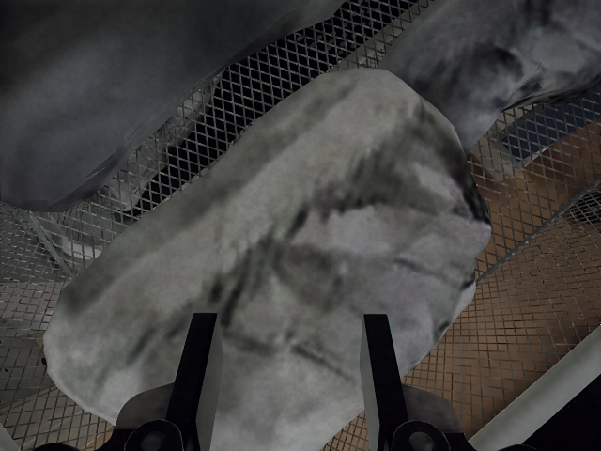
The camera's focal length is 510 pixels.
**What distance separates point (408,98) from the camera, in centimeters? A rough figure will do.**
23 cm

**Side of point (408,98) with respect to the end effector: left or right?**
right

**In the image from the wrist camera, what shift lines the gripper up on point (311,351), in centimeters? A rough figure will do.**
1 cm to the right / 5 cm down

**Sideways and up-down adjustment to point the claw at point (269,431), in centimeters? A rough figure will do.**
1 cm to the left / 7 cm down

**what's the forward distance to point (269,431) from the fingertips along the gripper's pointing direction
Measure in centimeters. A rough figure will do.**
2 cm

